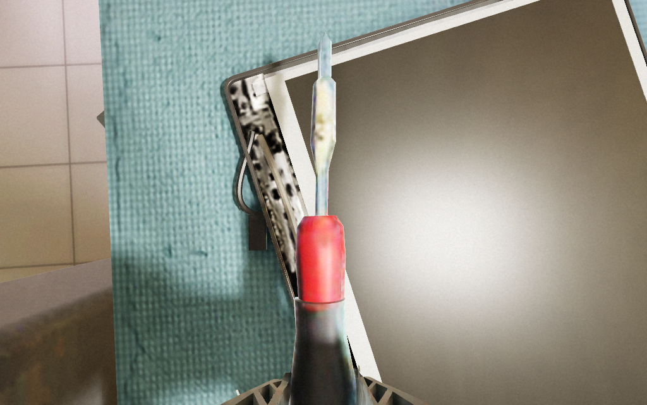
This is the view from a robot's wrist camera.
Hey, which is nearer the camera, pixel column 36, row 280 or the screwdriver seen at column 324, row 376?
The screwdriver seen at column 324, row 376
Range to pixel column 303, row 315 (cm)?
11.2 cm
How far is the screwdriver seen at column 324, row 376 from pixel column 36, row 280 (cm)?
28.2 cm
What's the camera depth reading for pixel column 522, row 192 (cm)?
16.3 cm
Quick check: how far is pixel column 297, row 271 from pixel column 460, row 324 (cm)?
9.8 cm
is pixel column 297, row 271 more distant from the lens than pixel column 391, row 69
No
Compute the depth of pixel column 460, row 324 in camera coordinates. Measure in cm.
16.1 cm
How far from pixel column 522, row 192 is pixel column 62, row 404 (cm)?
30.6 cm
